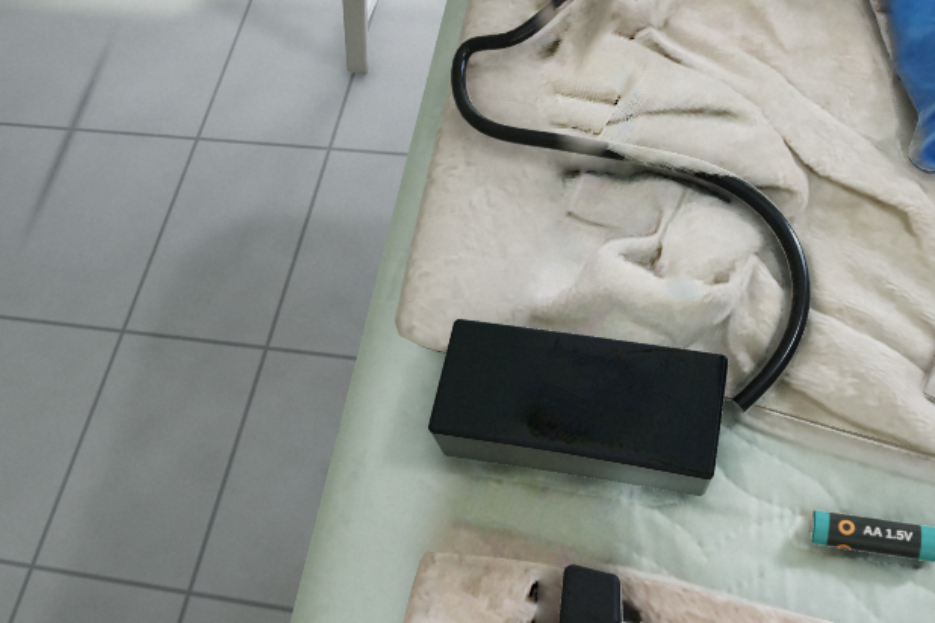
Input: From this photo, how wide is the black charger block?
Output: 61 mm
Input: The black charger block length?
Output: 120 mm
